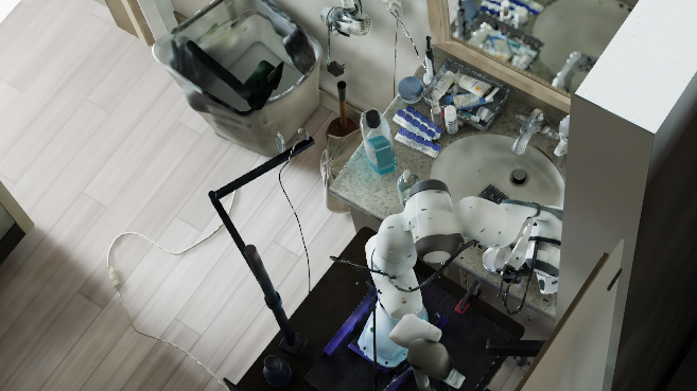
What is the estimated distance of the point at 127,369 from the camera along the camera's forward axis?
478.9cm

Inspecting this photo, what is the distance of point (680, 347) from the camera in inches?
178.90

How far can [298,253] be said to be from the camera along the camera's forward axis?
490.7 cm

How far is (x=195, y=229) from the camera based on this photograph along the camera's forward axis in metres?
5.002

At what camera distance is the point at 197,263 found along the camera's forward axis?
494.0 cm

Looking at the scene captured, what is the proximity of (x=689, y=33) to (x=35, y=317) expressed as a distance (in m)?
3.205

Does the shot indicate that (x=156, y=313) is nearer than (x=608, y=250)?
No

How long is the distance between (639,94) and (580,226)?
19.84 inches

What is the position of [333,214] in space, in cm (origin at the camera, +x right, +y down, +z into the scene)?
(-5.5, 7.0, 496.0)

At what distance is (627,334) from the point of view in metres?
3.211

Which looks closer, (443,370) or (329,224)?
(443,370)

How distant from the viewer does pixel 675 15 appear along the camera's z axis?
2.346 meters

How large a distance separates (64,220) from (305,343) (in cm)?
150.3

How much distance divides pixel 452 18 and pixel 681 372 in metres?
1.466

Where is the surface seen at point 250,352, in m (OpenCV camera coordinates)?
(-0.345, 0.555, 4.761)

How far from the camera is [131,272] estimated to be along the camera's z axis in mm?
4956
